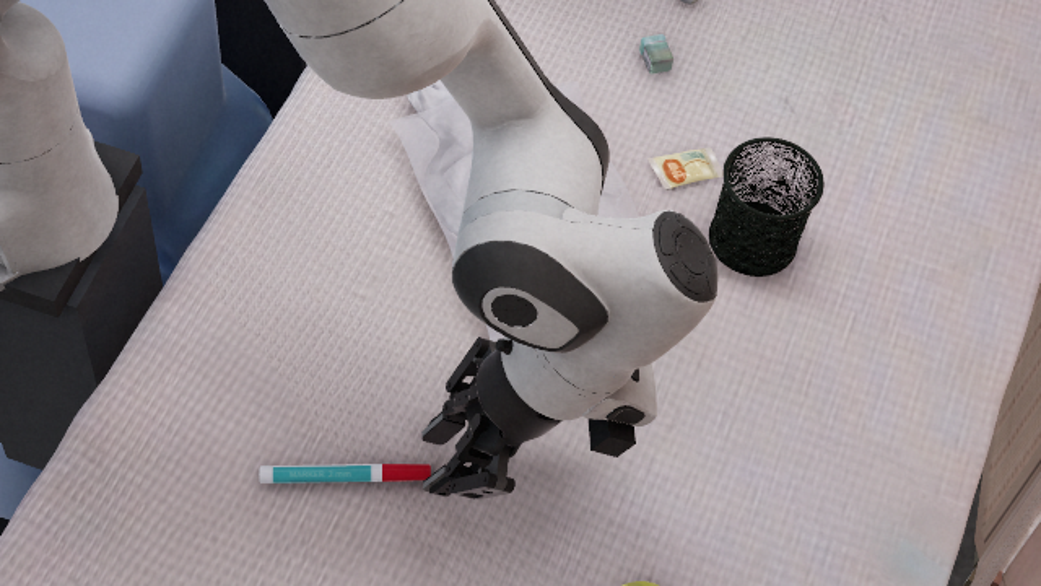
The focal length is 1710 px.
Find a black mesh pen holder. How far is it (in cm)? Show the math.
Location: (755, 249)
Opposite edges: (733, 269), (789, 141)
Size in the image = √((789 − 733)² + (269 − 141)²) = 140 px
True size ≈ 12.9 cm
Depth = focal length × true size ÷ size in the image = 1710 × 12.9 ÷ 140 = 157.6 cm
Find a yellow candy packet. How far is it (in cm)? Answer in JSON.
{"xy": [680, 165], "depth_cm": 162.4}
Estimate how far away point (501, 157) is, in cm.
120.0
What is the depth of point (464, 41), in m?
1.039
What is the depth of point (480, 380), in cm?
130.5
